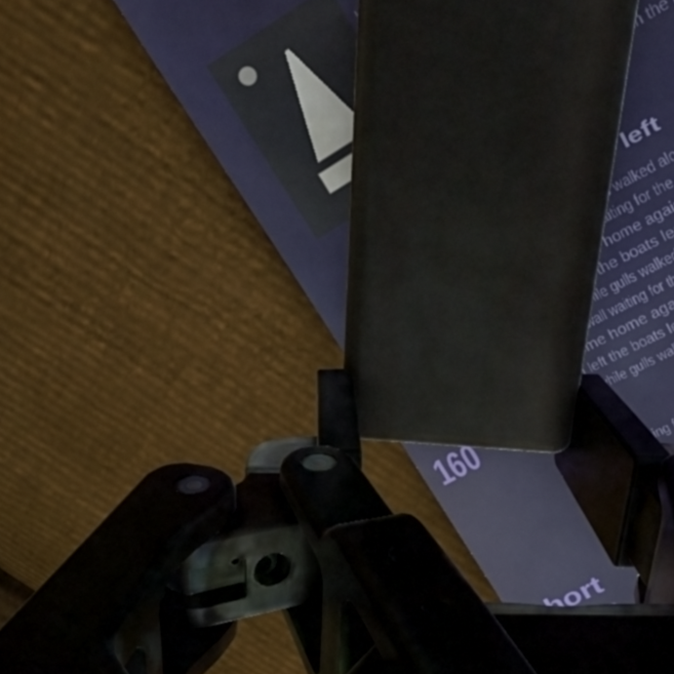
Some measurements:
The point at x=235, y=362 appears at a camera distance of 0.234 meters.
Comparing how far the point at x=313, y=470 and the point at x=297, y=206 are from the camera, the nearer is the point at x=313, y=470.
The distance from the camera to the point at x=593, y=227 comes out to 0.145 meters.
Relative to the camera, the point at x=611, y=300 sits at a depth of 0.205 meters.
Out of the point at x=454, y=197 and the point at x=663, y=367, closest to the camera is the point at x=454, y=197.
